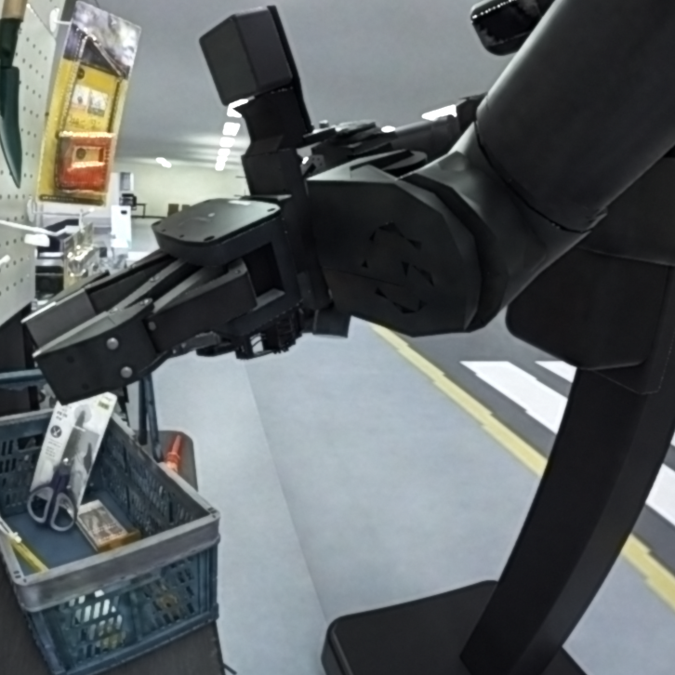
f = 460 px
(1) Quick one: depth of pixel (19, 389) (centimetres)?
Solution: about 34.3 cm
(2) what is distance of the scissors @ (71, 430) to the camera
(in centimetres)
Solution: about 50.9 cm
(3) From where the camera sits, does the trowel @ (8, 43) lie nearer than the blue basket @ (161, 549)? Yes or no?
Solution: yes
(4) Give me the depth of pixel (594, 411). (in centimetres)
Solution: about 64.5 cm
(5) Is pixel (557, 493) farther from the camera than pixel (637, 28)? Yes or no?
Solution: yes
